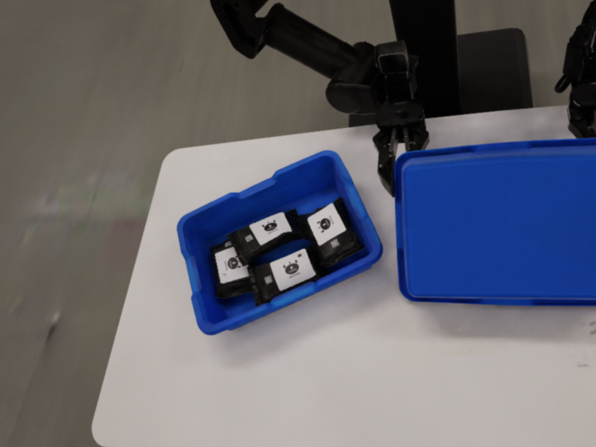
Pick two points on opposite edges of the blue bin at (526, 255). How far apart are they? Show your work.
Physical size ≈ 24.3 cm
Edges: (510, 141), (510, 305)
Apparent size = 305 − 141 = 164 px
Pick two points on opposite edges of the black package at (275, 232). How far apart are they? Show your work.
Physical size ≈ 12.9 cm
Edges: (234, 250), (301, 222)
Apparent size = √((301 − 234)² + (250 − 222)²) = 73 px
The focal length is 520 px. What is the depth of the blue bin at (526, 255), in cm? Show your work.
Distance = focal length × physical size ÷ apparent size = 520 × 24.3 ÷ 164 = 77.0 cm
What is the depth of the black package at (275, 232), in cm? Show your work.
Distance = focal length × physical size ÷ apparent size = 520 × 12.9 ÷ 73 = 91.9 cm
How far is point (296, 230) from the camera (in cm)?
92.1
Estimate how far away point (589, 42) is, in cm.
77.8
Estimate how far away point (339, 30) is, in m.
2.310
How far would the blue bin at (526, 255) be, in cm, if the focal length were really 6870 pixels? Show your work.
Distance = focal length × physical size ÷ apparent size = 6870 × 24.3 ÷ 164 = 1017.9 cm
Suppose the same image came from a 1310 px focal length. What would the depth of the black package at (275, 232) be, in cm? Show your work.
Distance = focal length × physical size ÷ apparent size = 1310 × 12.9 ÷ 73 = 231.5 cm
